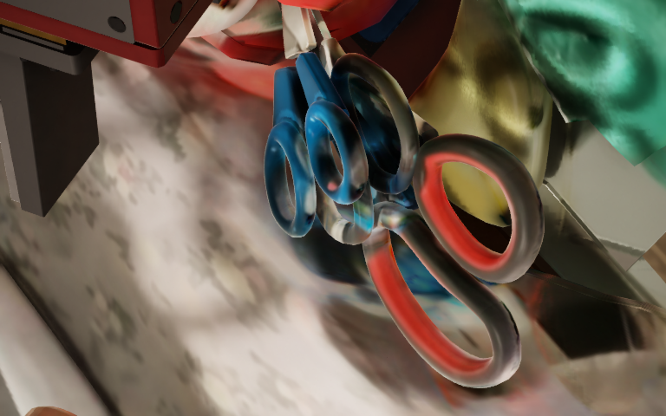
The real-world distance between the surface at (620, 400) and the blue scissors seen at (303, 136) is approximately 0.159m.
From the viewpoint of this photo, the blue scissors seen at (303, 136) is 0.817m away.
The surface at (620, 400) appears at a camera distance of 0.888m.
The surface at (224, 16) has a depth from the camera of 0.828m.
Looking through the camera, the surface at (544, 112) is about 0.875m away.
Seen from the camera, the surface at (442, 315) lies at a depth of 0.894m.
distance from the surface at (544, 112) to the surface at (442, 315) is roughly 0.080m
